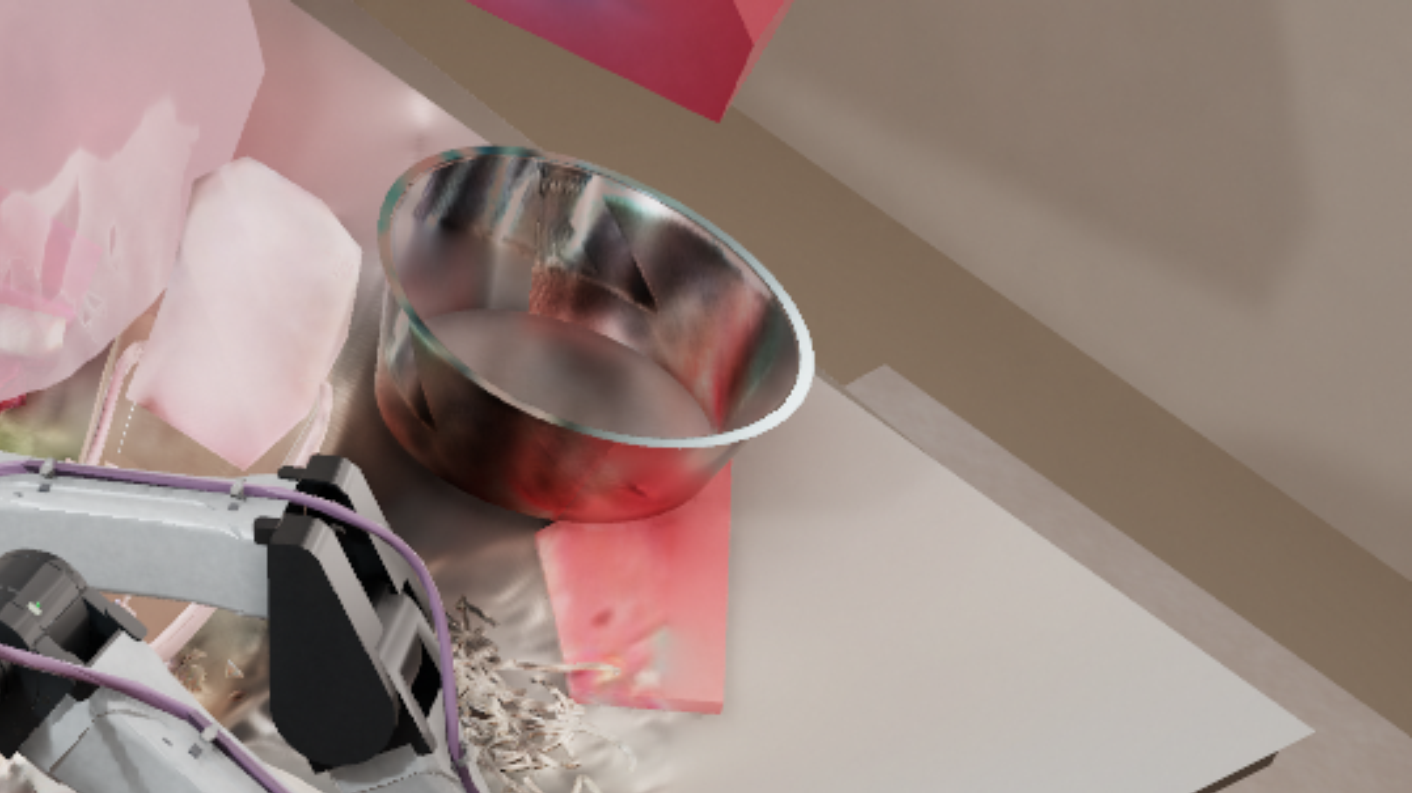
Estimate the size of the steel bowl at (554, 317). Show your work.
Actual size ≈ 26.9 cm
Edges: (379, 332), (809, 339)
Apparent size = sqrt((809 - 379)^2 + (339 - 332)^2) = 430 px
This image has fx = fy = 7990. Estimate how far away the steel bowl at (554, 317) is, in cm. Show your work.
Distance from the camera = focal length * actual size / apparent size = 7990 * 26.9 / 430 = 499.8 cm
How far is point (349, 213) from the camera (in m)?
4.91
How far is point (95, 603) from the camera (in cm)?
349.3
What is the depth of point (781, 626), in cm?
471.5
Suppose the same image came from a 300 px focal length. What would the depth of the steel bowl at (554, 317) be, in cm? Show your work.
Distance from the camera = focal length * actual size / apparent size = 300 * 26.9 / 430 = 18.8 cm
